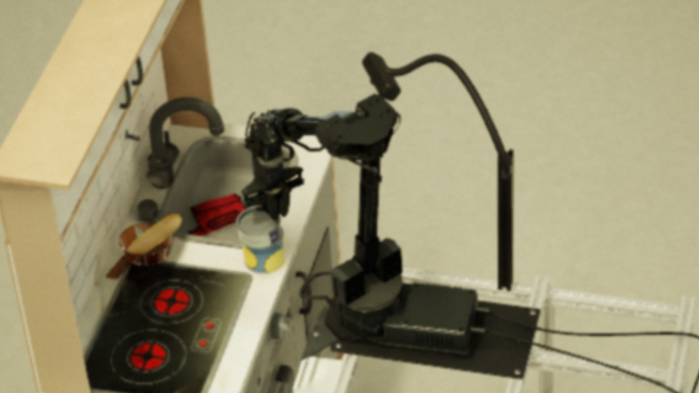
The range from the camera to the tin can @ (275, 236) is 3.11m.
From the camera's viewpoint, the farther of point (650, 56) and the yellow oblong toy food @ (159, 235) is point (650, 56).
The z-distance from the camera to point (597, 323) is 3.99m.
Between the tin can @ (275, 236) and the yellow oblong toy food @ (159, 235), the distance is 0.19m.
